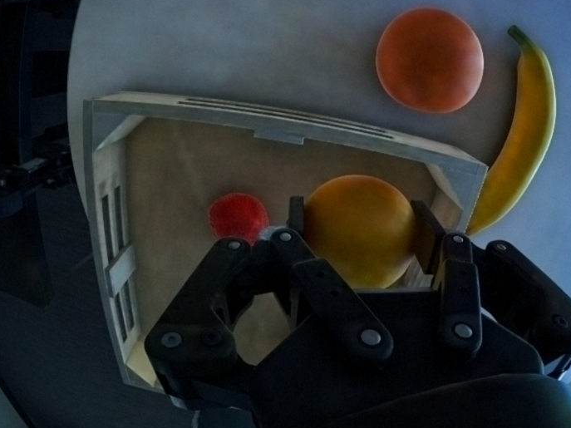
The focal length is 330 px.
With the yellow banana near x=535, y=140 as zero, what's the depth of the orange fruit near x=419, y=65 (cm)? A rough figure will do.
-4
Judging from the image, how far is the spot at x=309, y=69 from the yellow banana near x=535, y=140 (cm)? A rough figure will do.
18
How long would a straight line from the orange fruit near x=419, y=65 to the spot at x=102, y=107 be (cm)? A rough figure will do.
20
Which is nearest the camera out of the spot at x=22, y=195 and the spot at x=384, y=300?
spot at x=384, y=300
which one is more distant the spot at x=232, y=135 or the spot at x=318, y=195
spot at x=232, y=135
